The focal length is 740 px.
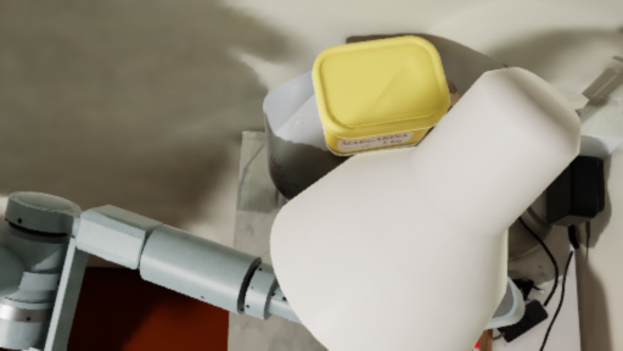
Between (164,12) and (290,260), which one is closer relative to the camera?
(290,260)

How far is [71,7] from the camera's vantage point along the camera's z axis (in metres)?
0.734

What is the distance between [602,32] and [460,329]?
1.579 feet

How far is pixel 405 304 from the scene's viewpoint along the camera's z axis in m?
0.364

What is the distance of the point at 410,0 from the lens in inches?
27.69

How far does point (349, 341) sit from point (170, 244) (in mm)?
307

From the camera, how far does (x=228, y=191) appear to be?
4.135ft

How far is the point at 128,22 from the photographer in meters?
0.757

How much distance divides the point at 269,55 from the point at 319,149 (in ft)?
0.384

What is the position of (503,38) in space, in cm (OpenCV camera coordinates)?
(19.9, -14.2, 76.2)

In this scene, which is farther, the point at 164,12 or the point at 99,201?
the point at 99,201

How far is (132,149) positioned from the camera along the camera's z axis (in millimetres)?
1088

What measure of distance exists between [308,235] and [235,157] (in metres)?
0.729

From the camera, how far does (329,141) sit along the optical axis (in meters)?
0.773

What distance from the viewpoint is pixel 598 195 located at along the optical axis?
926 millimetres

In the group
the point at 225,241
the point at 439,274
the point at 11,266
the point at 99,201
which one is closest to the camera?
the point at 439,274

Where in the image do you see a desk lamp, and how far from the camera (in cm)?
(388, 235), 36.6 cm

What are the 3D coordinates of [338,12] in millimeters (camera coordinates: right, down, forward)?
(27, -160, 727)
